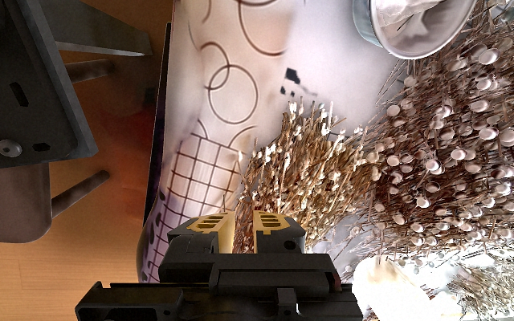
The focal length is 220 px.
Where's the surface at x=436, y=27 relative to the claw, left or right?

right

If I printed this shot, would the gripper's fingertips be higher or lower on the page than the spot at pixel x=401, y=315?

higher

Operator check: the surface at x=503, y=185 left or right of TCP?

right

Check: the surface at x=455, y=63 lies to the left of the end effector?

nope

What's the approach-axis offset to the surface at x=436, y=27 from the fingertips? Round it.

4cm

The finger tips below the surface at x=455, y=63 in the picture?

yep

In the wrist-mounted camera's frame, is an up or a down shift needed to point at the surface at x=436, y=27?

up

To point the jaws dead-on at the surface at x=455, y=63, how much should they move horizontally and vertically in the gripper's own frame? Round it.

right: 16cm, up: 12cm

